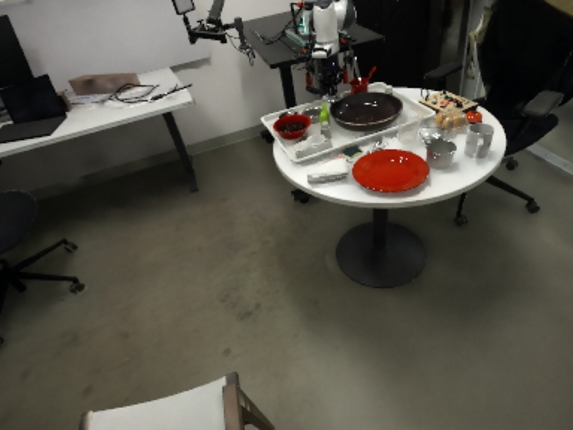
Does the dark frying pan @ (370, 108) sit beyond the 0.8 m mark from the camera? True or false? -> True.
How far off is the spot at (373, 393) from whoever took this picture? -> About 1.39 m.
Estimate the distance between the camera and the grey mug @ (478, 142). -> About 1.15 m.
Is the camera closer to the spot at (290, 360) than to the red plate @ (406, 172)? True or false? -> False.
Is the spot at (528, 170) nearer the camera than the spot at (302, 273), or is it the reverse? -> The spot at (302, 273).
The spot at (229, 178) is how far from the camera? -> About 2.71 m.
